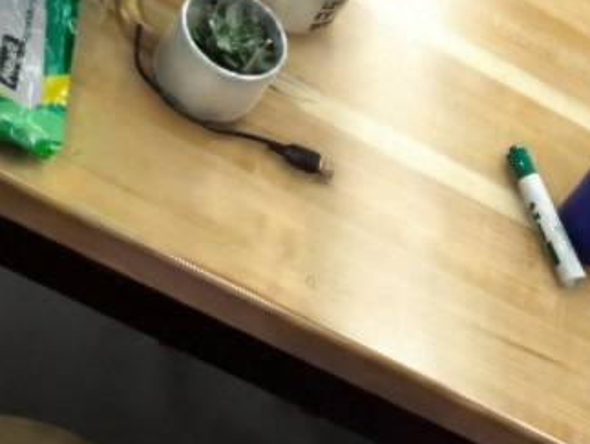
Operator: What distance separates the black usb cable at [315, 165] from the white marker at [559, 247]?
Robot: 0.7 ft
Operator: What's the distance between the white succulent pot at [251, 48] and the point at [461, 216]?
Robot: 0.7 ft
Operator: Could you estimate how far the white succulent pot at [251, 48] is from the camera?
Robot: 3.7 ft
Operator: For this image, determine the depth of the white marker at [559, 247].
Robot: 4.0 ft
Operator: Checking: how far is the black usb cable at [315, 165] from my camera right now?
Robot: 3.8 ft
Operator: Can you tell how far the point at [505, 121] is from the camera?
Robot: 4.2 ft
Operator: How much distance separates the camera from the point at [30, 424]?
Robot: 4.4 ft
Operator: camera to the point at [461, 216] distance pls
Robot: 4.0 ft
